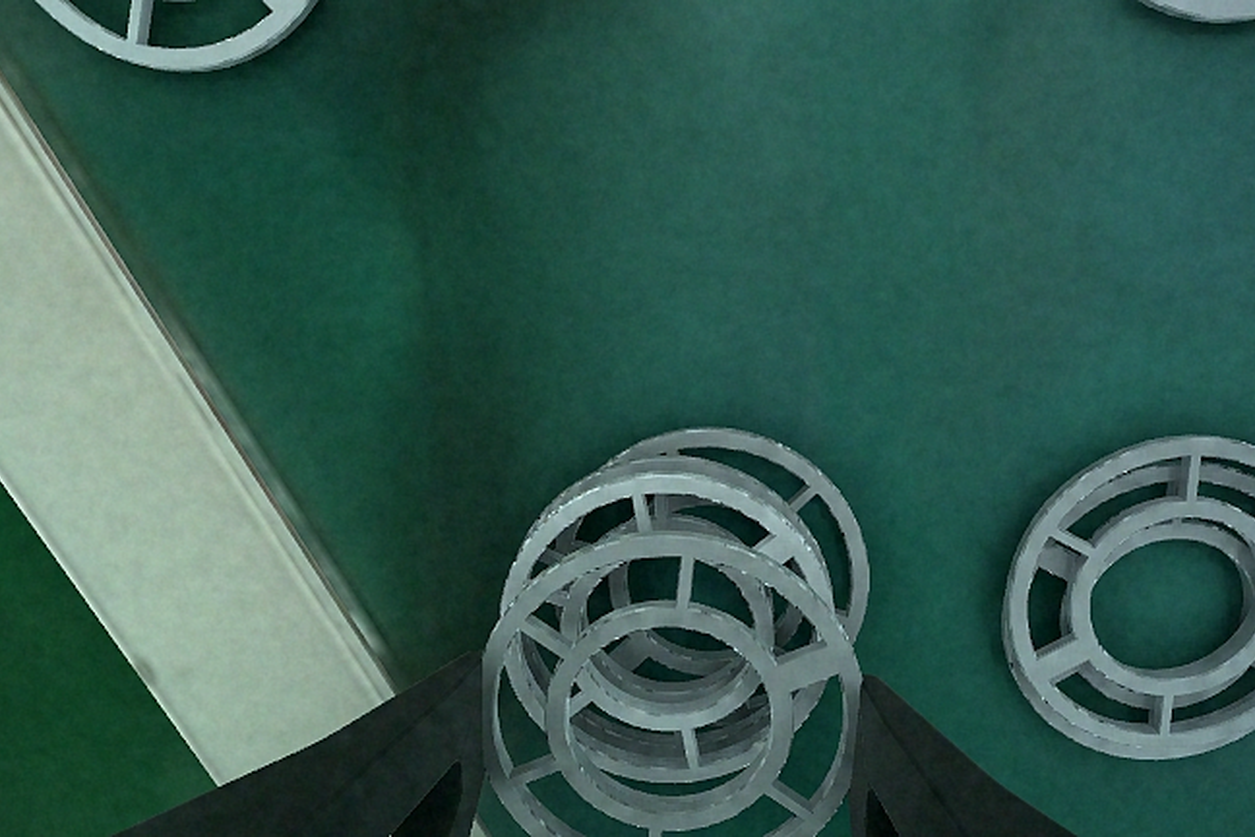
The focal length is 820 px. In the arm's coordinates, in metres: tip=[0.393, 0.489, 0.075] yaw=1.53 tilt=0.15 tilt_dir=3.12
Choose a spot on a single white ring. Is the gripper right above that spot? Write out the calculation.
Single white ring: at (277, 26)
Going straight down, the gripper lands at: (680, 610)
Error right in the image ≈ -0.063 m
Error up in the image ≈ 0.090 m
Image right, in the arm's axes = (cos(yaw), sin(yaw)) = (cos(1.53), sin(1.53)) = (0.041, 0.999)
Image up, in the arm's axes = (-sin(yaw), cos(yaw)) = (-0.999, 0.041)
Move = error right · image right + error up · image up = -0.063 · (0.041, 0.999) + 0.090 · (-0.999, 0.041) = (-0.092, -0.059) m
Goal = tip + move = (0.393, 0.489) + (-0.092, -0.059) = (0.301, 0.430) m
Length of the move = √((-0.092)² + (-0.059)²) = 0.109 m
Lined up (within 0.02 m)? 0.109 ≥ 0.02, so no
